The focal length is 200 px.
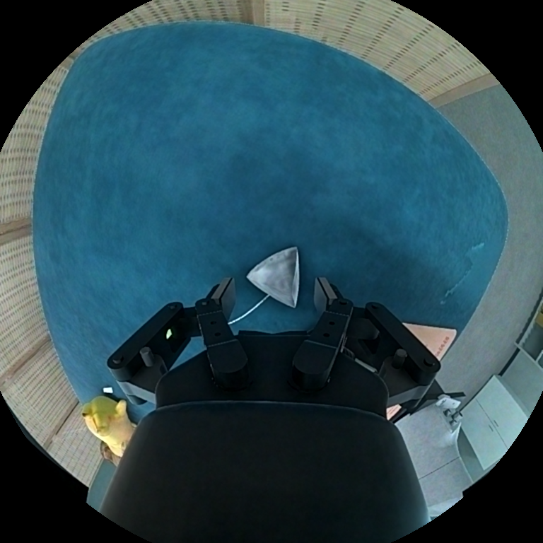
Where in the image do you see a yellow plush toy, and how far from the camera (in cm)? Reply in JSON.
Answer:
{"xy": [105, 421], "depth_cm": 21.9}

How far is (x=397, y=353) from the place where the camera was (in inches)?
2.62

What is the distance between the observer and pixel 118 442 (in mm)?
222

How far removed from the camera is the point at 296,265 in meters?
0.161

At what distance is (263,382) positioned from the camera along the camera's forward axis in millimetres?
61

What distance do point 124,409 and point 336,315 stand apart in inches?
17.90

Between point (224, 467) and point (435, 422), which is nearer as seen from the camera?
point (224, 467)

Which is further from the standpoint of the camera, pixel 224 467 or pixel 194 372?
pixel 194 372

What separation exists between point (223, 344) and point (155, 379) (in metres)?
0.034

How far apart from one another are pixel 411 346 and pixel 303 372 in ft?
0.172

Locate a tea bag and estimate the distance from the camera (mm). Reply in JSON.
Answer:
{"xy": [276, 267], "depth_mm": 165}

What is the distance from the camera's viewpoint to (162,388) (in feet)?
0.179

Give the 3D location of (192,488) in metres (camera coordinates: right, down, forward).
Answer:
(-0.010, 0.027, 0.013)

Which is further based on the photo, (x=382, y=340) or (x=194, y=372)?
(x=382, y=340)

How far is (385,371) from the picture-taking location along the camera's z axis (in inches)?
2.67

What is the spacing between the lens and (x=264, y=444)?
2.1 cm

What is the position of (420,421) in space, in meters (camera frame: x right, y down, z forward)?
(0.285, 0.288, 0.240)

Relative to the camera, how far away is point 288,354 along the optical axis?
0.242ft
